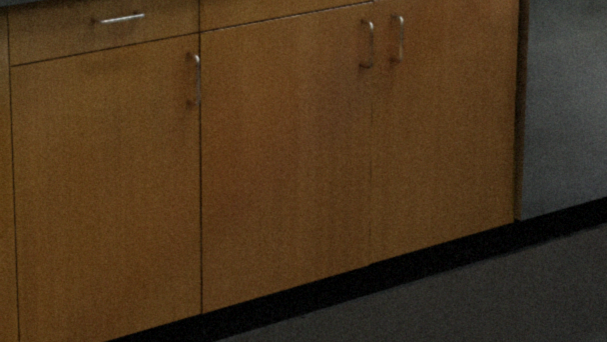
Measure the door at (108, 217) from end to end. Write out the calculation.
Actual span ≈ 58.6 cm
Edge pixels: (103, 49), (113, 338)
Span in the image = √((113 - 103)² + (338 - 49)²) = 289 px
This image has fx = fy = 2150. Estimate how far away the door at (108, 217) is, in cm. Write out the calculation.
Distance = focal length × actual span / span in the image = 2150 × 58.6 / 289 = 436.0 cm
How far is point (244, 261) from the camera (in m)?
4.44
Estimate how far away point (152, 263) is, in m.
4.27
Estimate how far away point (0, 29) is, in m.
3.89
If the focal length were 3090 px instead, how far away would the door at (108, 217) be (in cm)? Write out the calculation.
Distance = focal length × actual span / span in the image = 3090 × 58.6 / 289 = 626.6 cm
